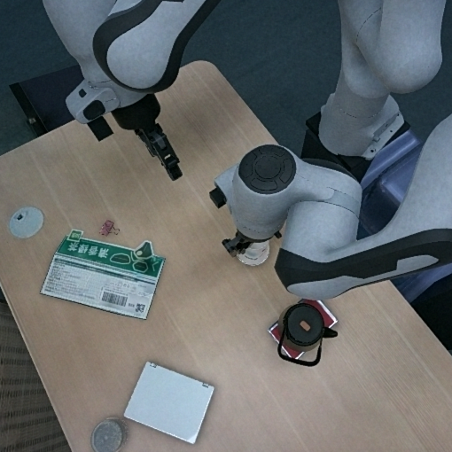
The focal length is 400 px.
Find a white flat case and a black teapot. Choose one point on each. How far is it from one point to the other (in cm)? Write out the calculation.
White flat case: pixel (157, 385), depth ≈ 76.3 cm
Black teapot: pixel (289, 338), depth ≈ 75.1 cm
Offset across the image ≈ 26.8 cm
Depth offset = 76.3 - 75.1 = 1.2 cm
Total distance = √(offset across the image² + depth offset²) = √(26.8² + 1.2²) = 26.8 cm
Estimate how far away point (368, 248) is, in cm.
41.4
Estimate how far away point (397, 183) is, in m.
0.930
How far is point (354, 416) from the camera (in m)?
0.763
